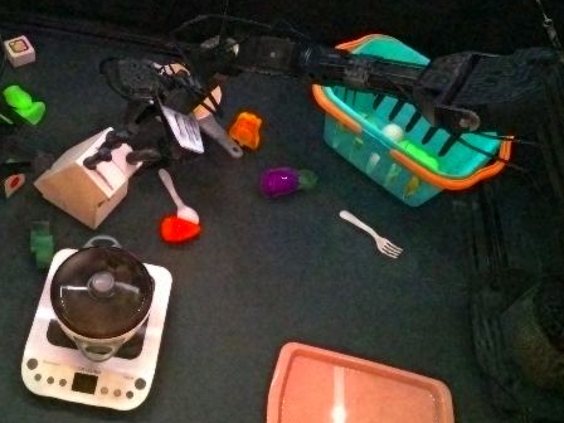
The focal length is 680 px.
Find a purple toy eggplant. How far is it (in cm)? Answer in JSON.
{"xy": [307, 180], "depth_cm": 98.6}
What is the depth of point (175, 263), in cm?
91.0
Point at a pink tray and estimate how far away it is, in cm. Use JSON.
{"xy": [315, 419], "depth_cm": 81.2}
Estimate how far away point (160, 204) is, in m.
0.960
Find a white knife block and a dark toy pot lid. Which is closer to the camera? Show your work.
White knife block: at (64, 184), depth ≈ 87.7 cm
Dark toy pot lid: at (86, 288), depth ≈ 76.4 cm
Compare the depths: 76.4 < 87.7
Closer: dark toy pot lid
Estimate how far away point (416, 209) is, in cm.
101.1
